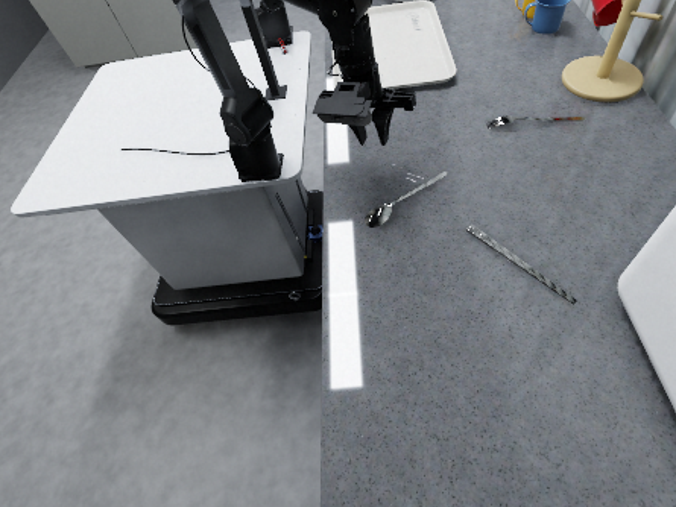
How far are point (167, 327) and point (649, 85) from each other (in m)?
1.69

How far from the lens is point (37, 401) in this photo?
61.50 inches

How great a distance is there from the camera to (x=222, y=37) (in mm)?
723

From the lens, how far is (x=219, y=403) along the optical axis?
1.45 meters

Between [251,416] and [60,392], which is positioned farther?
[60,392]

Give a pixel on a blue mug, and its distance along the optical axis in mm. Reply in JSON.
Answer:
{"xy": [549, 18], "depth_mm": 914}

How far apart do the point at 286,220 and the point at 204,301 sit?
1.567 ft

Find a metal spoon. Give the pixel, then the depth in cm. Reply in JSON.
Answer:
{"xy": [374, 216], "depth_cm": 68.6}

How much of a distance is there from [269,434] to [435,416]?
1008 millimetres

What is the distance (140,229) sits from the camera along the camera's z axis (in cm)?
127.0

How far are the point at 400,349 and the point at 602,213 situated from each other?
0.40 meters

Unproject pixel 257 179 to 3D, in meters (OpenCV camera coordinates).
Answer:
(-0.179, -0.165, 0.924)

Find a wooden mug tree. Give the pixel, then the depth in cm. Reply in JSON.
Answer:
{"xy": [581, 73], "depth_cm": 82.2}

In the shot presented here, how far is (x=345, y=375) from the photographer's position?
54.9 cm

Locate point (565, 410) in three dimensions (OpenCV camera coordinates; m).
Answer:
(0.276, 0.190, 0.481)

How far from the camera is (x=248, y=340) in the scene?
61.89 inches

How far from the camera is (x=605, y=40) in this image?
0.94 meters

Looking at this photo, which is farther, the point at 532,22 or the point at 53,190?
the point at 53,190

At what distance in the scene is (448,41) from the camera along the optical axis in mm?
984

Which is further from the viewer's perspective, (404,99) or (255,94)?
(255,94)
